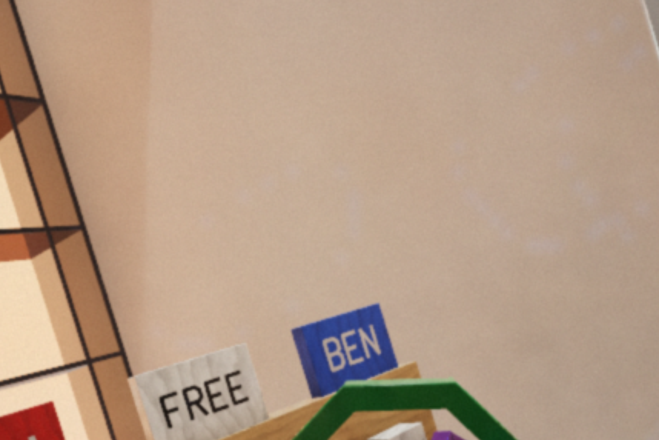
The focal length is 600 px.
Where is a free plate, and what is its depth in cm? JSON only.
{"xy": [168, 411], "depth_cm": 21.8}
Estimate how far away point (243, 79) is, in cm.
53.1
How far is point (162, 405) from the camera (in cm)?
21.8
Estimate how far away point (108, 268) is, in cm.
67.3
